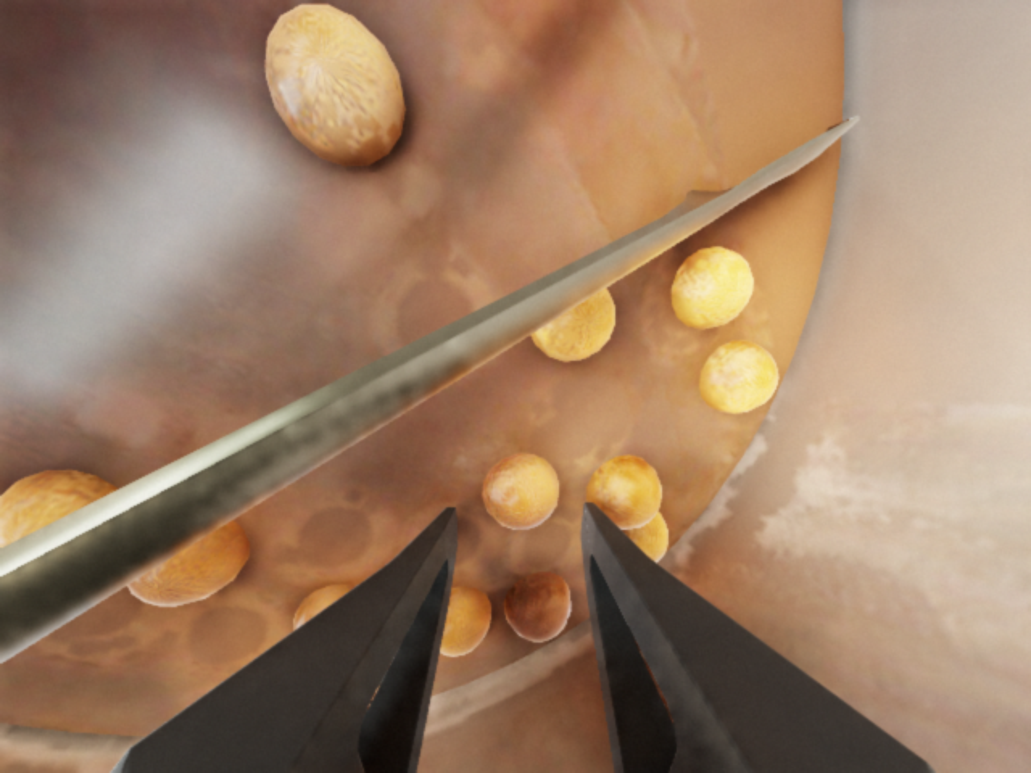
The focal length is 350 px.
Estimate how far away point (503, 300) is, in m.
0.060
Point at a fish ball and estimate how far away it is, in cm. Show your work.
Position in the image: (524, 480)
Edges: (482, 491), (558, 491)
Size in the image = 558 - 482 = 76 px
Real size ≈ 2.5 cm
Distance = focal length * real size / size in the image = 350 * 2.5 / 76 = 11.5 cm
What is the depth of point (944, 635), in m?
0.083
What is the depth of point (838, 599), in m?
0.100
